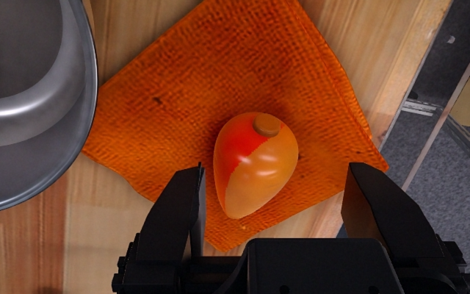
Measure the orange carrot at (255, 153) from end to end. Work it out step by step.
Actual size: about 4.0 cm
Opposite edges: (216, 193), (285, 124)
Apparent size = sqrt((285 - 216)^2 + (193 - 124)^2) = 98 px
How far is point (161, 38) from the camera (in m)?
0.16
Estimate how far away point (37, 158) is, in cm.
15.5
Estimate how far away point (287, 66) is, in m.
0.16
